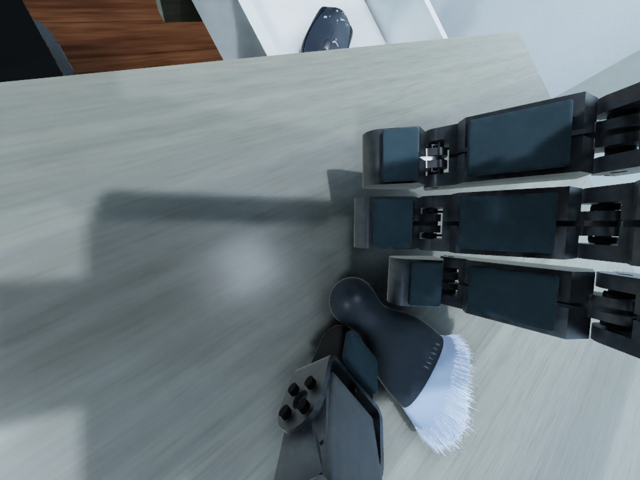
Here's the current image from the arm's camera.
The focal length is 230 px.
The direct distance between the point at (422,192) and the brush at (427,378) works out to 11.9 cm.
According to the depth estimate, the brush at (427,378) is 12.0 cm from the camera.
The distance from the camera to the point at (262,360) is 10.5 cm.
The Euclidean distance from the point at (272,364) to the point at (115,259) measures 7.9 cm.
